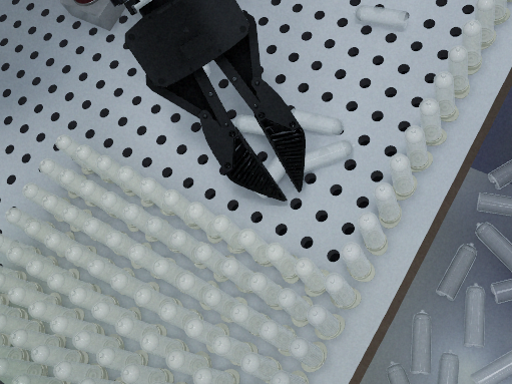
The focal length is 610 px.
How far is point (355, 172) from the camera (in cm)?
49.4
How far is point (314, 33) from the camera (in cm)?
55.8
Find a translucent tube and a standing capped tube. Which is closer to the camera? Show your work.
Translucent tube: at (478, 331), depth: about 45.9 cm
Standing capped tube: at (299, 345), depth: about 40.0 cm
Depths: 40.0 < 45.9
Answer: standing capped tube
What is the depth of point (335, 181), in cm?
49.6
